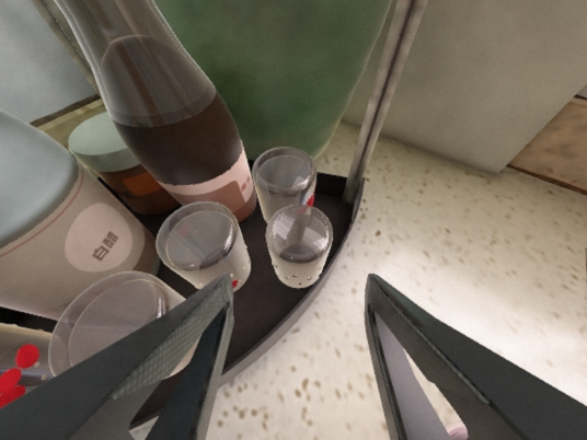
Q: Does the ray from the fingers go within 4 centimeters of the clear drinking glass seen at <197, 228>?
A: no
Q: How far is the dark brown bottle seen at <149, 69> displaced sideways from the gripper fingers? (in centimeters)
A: left 5.9 centimeters
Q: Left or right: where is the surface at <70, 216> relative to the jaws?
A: left
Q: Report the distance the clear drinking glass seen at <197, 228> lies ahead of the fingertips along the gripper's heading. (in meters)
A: 0.052 meters
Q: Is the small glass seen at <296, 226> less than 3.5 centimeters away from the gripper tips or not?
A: no
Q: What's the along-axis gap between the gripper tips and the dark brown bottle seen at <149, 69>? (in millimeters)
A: 28 millimeters
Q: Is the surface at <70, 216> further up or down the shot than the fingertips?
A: up
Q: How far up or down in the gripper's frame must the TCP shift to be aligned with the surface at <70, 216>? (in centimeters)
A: up 1.9 centimeters
